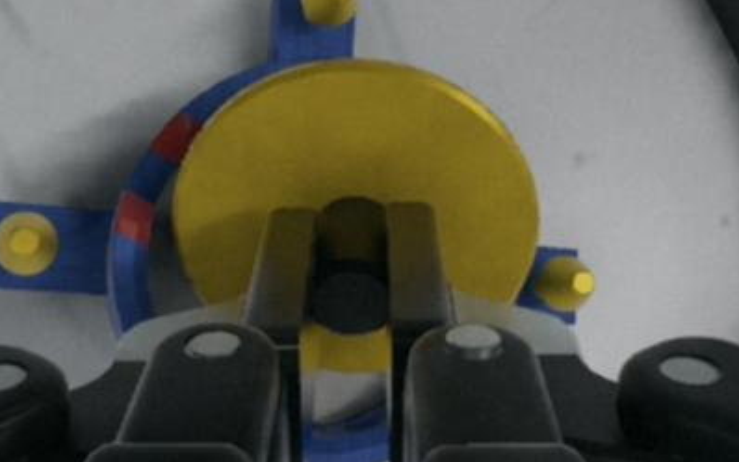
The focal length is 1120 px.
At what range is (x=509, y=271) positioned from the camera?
156mm

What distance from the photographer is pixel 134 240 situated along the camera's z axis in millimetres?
156

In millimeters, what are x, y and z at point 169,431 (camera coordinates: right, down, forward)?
(-16, 16, 90)

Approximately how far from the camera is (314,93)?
14.2 cm

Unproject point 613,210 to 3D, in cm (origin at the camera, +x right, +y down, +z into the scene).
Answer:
(4.6, -0.4, 21.2)

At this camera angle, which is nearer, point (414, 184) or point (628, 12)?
point (414, 184)

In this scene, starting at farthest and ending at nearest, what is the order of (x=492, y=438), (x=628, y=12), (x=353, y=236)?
(x=628, y=12)
(x=353, y=236)
(x=492, y=438)

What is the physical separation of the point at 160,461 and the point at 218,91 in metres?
0.089

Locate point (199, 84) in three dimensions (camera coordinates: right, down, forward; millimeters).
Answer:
(-29, -25, 193)

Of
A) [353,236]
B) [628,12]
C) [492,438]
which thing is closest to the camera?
[492,438]

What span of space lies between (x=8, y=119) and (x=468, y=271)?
8.2 centimetres

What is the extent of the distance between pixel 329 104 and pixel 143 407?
0.059 metres

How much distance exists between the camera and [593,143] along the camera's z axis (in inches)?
8.34

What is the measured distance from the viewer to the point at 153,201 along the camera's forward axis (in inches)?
6.62

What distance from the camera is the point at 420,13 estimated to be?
20.4 centimetres

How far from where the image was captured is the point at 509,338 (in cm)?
10.5

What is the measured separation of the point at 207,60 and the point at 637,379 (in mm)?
117

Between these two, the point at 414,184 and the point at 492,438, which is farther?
the point at 414,184

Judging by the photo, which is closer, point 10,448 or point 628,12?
point 10,448

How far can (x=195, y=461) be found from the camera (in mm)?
79

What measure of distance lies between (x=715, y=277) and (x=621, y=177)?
27 millimetres

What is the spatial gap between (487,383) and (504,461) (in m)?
0.018

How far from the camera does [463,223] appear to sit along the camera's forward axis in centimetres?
15.2
